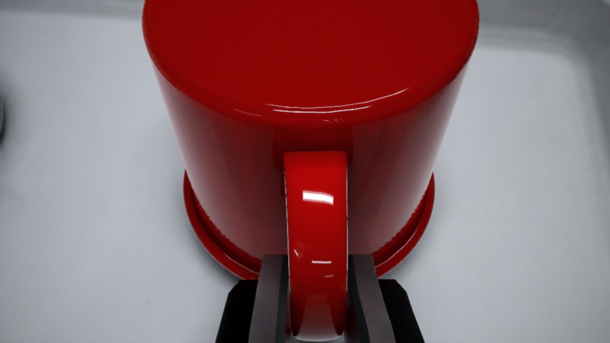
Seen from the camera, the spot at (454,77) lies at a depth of 102 mm.
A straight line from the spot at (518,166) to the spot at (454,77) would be 117 mm long.
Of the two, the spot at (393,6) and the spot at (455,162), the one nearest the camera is the spot at (393,6).
